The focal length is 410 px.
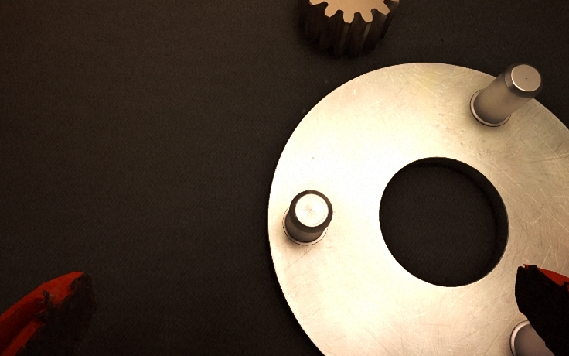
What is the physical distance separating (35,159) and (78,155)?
17mm

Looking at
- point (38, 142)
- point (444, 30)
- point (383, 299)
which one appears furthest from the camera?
point (444, 30)

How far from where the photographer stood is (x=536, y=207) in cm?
16.2

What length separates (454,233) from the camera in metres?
0.167

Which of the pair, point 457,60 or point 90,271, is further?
point 457,60

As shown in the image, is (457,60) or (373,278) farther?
(457,60)

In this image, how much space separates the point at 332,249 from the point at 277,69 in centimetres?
8.4

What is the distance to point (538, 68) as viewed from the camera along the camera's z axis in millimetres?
188

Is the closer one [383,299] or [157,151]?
[383,299]

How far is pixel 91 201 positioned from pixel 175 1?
0.325 feet

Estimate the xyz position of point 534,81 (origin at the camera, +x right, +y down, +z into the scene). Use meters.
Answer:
(0.091, -0.035, 0.148)

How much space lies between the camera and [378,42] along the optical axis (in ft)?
0.620

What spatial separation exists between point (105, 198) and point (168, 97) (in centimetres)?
5.0

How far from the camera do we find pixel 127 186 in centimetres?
16.8

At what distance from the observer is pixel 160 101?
178 millimetres

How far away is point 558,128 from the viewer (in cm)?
17.2

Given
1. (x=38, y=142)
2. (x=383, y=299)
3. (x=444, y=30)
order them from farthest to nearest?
1. (x=444, y=30)
2. (x=38, y=142)
3. (x=383, y=299)

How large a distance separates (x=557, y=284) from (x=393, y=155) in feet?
0.289

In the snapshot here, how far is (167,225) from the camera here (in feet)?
0.539

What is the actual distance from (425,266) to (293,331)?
0.190 feet

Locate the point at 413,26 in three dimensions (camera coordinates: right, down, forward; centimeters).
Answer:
(6.0, -7.1, 19.2)

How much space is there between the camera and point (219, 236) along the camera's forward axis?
0.164m

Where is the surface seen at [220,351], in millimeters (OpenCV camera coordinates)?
(-24, 64, 153)
